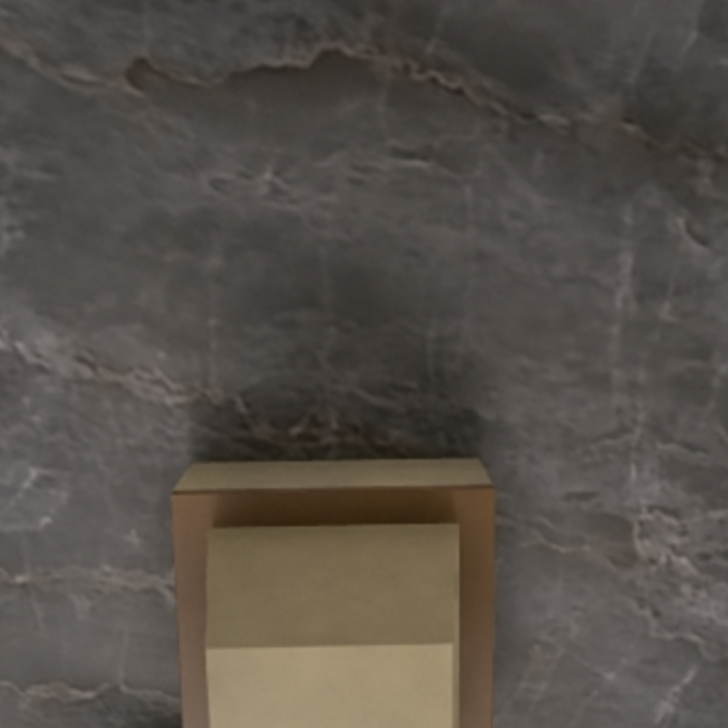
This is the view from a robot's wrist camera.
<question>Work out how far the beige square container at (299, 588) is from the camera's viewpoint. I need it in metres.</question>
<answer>I'd estimate 0.130 metres.</answer>
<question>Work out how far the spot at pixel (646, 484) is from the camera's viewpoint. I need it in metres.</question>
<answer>I'd estimate 0.169 metres.</answer>
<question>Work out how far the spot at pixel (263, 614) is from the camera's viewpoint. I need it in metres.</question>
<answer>I'd estimate 0.123 metres.</answer>
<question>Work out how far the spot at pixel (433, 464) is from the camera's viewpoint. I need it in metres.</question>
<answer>I'd estimate 0.164 metres.</answer>
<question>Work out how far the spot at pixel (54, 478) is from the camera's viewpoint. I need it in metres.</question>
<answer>I'd estimate 0.168 metres.</answer>
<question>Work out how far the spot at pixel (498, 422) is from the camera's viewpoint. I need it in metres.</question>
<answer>I'd estimate 0.167 metres.</answer>
